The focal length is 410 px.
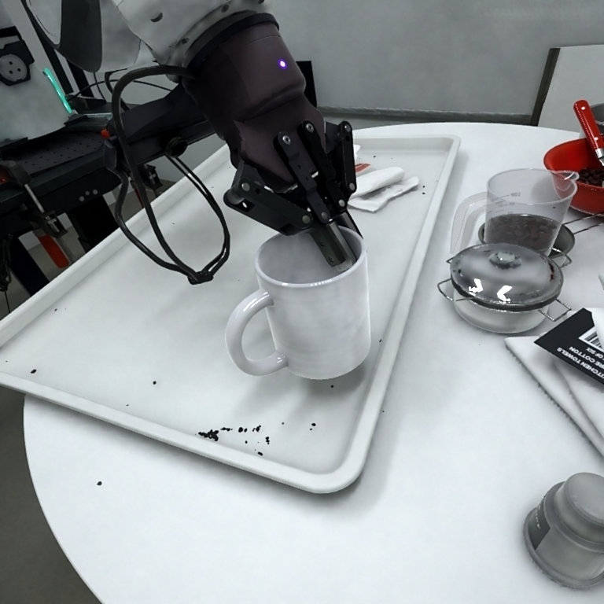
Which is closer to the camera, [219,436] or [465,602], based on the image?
[465,602]

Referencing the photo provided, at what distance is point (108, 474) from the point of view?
33.7 centimetres

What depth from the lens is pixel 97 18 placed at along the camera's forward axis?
0.29 m

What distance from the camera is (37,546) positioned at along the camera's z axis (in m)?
1.02

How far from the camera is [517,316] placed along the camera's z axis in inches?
14.64

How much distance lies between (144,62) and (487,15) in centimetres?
115.4

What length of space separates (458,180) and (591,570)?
538 mm

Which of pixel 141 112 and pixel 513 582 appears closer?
pixel 513 582

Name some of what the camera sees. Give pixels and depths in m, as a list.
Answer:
- pot lid (476, 268): 0.386 m
- black rectangular packaging (571, 340): 0.322 m
- clear plastic cup (537, 197): 0.462 m
- white mug (314, 292): 0.267 m
- spice shaker (560, 546): 0.223 m

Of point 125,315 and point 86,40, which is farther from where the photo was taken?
point 125,315

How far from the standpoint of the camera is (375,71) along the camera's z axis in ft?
4.52

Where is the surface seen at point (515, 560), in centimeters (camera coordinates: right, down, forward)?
(13.2, 16.0, 25.2)

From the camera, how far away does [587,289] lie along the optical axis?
41.8cm

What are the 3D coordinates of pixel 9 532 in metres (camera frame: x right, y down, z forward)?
(-0.755, 0.594, 1.053)

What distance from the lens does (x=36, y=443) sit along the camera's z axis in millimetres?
371

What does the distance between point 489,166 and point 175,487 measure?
25.11 inches

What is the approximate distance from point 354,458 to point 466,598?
100 mm

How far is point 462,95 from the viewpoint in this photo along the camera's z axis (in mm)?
1274
